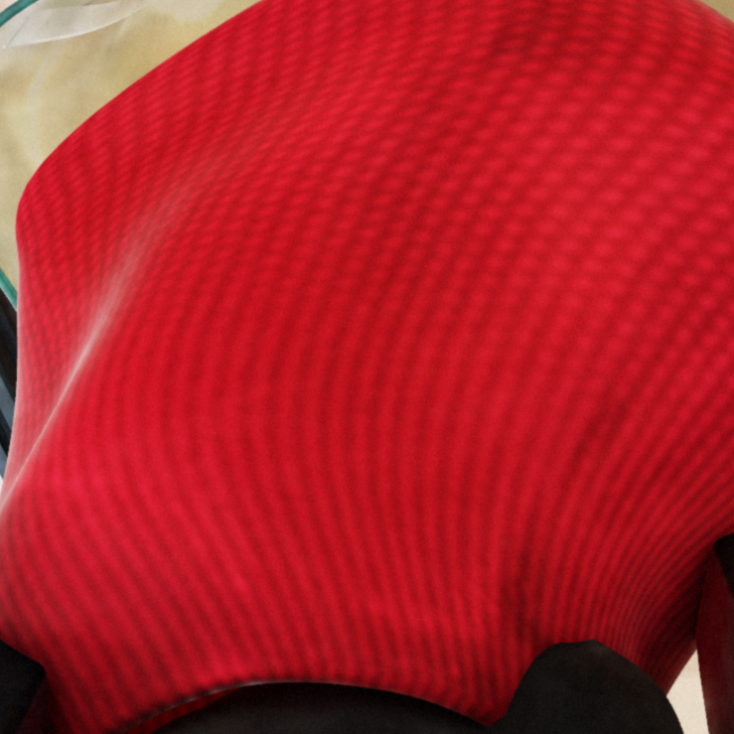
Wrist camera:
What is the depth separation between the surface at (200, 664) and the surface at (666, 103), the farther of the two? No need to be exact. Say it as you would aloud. Two centimetres
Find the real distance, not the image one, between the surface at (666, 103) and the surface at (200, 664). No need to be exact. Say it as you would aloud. Six centimetres
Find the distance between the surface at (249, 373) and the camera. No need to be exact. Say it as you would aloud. Ten centimetres
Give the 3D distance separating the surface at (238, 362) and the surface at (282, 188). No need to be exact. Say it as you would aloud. Two centimetres
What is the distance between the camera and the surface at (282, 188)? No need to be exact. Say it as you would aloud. Twelve centimetres
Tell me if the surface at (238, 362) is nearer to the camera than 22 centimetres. Yes
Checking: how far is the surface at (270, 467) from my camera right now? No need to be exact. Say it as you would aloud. Ten centimetres
